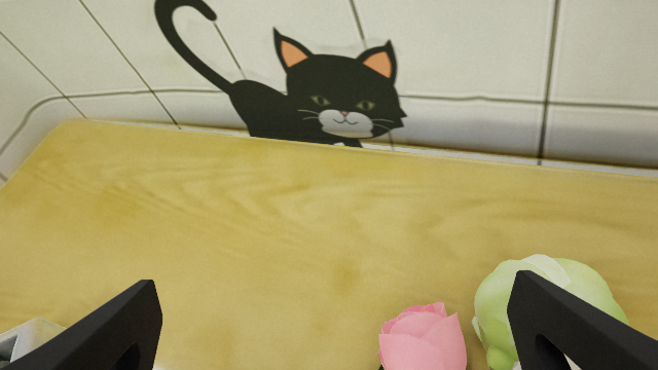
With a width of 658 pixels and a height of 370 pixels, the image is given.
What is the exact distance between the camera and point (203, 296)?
1.072 ft

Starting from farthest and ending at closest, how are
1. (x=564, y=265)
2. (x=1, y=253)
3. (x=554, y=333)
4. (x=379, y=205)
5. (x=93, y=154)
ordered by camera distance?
(x=93, y=154) > (x=1, y=253) > (x=379, y=205) > (x=564, y=265) > (x=554, y=333)

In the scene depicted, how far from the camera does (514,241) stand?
287mm

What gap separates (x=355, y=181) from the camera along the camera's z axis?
0.351 m

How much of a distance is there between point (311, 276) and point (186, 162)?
178 mm

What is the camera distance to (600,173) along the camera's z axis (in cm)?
29.9

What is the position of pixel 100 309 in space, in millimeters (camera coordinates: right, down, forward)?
(-46, 25, 92)

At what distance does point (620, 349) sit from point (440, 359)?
0.149 meters

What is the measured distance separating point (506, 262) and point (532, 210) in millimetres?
77

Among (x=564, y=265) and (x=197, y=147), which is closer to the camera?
(x=564, y=265)

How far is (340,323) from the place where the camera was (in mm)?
287

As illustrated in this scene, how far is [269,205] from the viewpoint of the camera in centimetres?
36.0

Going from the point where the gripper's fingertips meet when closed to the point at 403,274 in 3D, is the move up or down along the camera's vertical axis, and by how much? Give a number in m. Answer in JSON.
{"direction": "down", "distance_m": 0.031}

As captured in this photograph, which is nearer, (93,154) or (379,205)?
(379,205)

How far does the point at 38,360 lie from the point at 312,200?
0.280 metres

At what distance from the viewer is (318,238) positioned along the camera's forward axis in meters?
0.329

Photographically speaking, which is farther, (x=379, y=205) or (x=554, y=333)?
(x=379, y=205)

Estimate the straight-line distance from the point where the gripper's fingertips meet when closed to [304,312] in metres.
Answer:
0.194

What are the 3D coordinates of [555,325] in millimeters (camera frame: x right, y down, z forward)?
(45, 28, 91)

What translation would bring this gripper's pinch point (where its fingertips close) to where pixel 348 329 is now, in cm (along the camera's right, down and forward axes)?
(1.0, 6.2, 17.0)

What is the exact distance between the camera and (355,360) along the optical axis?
0.889ft

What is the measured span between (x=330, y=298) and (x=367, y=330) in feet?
0.109

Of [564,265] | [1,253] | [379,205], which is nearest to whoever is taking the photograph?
[564,265]

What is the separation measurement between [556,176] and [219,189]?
258mm

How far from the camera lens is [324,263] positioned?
12.42 inches

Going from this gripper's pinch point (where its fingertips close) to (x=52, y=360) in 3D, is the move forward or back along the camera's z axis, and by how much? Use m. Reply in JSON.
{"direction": "back", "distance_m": 0.039}

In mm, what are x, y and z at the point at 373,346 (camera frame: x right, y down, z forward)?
(27, 97, 273)
